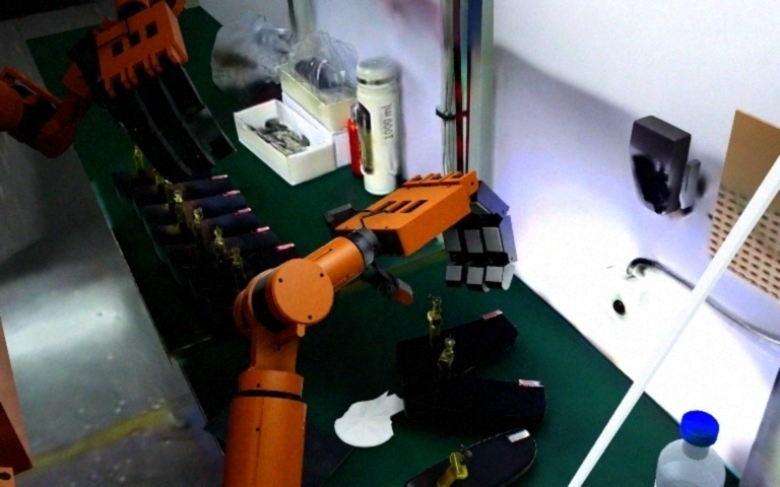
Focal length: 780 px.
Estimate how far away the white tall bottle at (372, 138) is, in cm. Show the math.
True size ≈ 8.8 cm
Edges: (355, 140), (401, 137)
Size in the image = √((401 − 355)² + (140 − 137)²) = 46 px
Depth = focal length × true size ÷ size in the image = 780 × 8.8 ÷ 46 = 149.2 cm
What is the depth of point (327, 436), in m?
1.04
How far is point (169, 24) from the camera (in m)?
1.10
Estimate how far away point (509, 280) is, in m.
1.01
